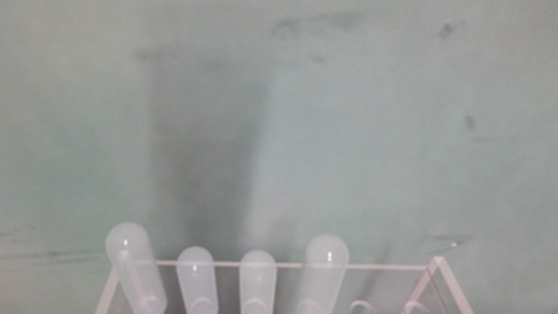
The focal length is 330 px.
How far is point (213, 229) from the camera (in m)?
0.184
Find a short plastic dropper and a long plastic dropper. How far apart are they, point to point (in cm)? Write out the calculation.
Short plastic dropper: at (252, 308), depth ≈ 12.3 cm
Long plastic dropper: at (149, 296), depth ≈ 12.7 cm
Gap in the image plane ≈ 4.0 cm
Depth gap = 12.7 − 12.3 = 0.4 cm
Total distance = √(gap in the image plane² + depth gap²) = √(4.0² + 0.4²) = 4.0 cm
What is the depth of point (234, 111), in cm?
13.5
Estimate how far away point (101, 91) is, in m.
0.126
